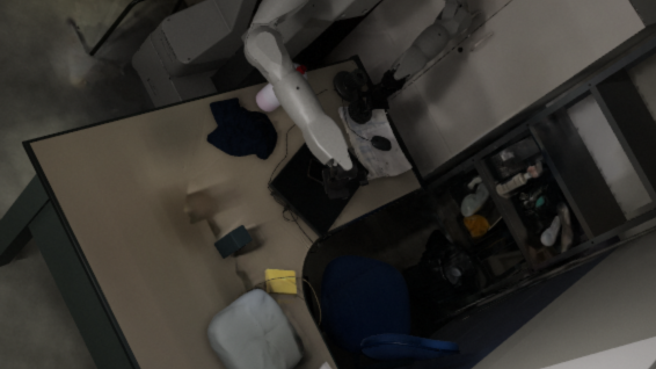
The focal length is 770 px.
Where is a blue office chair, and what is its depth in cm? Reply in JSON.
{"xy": [357, 286], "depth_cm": 293.9}
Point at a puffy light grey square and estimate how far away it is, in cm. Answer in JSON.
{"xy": [245, 325], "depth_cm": 223.9}
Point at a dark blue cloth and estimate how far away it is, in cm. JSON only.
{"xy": [259, 130], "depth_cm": 258.4}
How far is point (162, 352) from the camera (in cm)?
213.1
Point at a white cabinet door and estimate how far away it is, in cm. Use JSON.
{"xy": [516, 70], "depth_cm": 322.5}
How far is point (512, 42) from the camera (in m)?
3.20
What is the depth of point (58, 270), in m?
2.27
